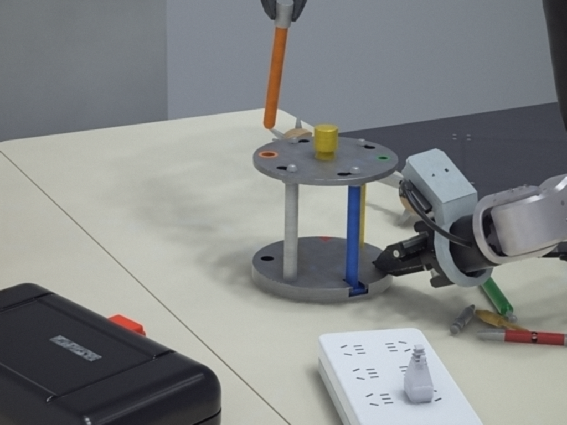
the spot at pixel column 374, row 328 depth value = 115.8 cm
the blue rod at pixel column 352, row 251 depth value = 120.3 cm
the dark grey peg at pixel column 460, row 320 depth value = 115.6 cm
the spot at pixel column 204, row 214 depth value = 142.5 cm
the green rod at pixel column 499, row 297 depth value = 119.6 cm
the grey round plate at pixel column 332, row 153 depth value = 122.2 cm
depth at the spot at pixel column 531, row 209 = 109.1 cm
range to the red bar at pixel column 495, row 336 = 113.5 cm
